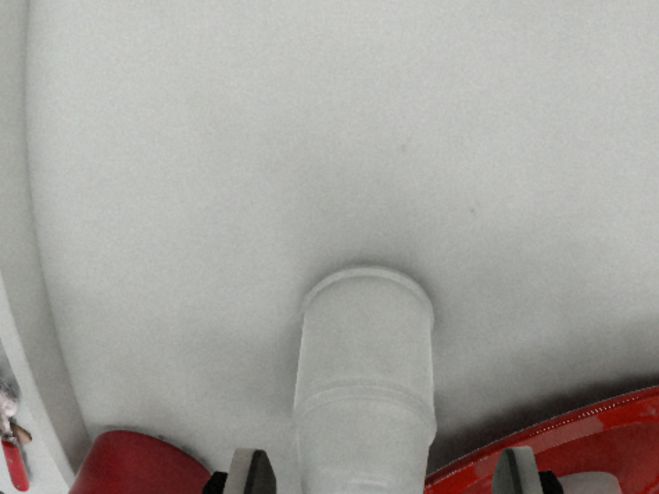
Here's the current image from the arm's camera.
To be in line with pixel (519, 440), the fingertips should slide 5 centimeters to the right.
For alignment with pixel (447, 168), the direction of travel is right.
Only counting the approach direction, pixel (519, 440) is forward of the fingertip plane by 3 centimeters.
In the wrist camera image, pointing straight at pixel (447, 168) requires the gripper to move up.
The along-axis distance from the fingertips to pixel (447, 168) works out to 5 centimeters.
